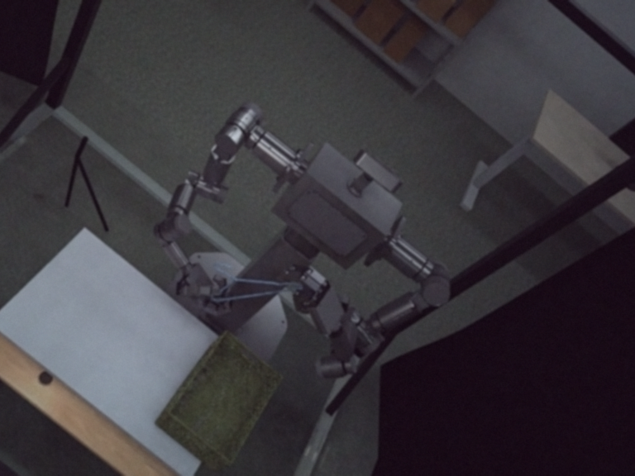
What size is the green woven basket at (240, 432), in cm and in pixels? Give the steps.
True size ~ 39.9 cm
Edge pixels: (187, 450), (257, 355)
Apparent size = sqrt((257 - 187)**2 + (450 - 355)**2) = 118 px
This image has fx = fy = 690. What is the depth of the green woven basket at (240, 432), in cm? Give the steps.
Depth = focal length * true size / apparent size = 690 * 39.9 / 118 = 233.3 cm
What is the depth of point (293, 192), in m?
2.14
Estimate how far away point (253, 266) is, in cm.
247.3
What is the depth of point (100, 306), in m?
2.35
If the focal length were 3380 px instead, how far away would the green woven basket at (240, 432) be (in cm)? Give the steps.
Depth = focal length * true size / apparent size = 3380 * 39.9 / 118 = 1142.9 cm
